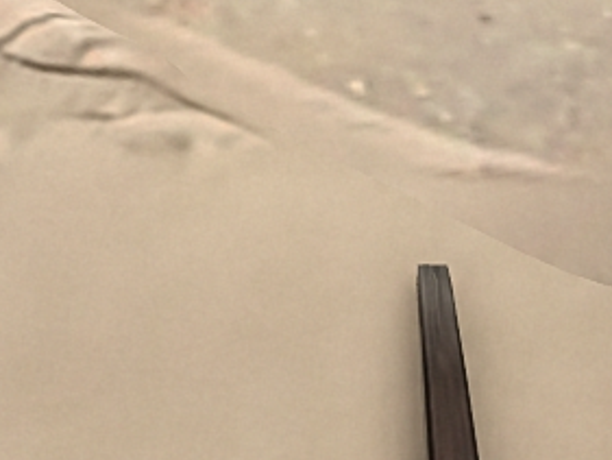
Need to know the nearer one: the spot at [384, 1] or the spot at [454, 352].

The spot at [454, 352].

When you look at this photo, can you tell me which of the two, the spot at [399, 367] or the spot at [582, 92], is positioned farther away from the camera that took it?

The spot at [582, 92].

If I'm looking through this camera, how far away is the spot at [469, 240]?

14.6 centimetres.

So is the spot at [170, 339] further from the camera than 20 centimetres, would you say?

No.

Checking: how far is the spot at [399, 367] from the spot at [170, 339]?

3.7 centimetres.

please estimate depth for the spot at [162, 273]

14.2 centimetres.

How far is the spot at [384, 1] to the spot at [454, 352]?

8.8 centimetres.

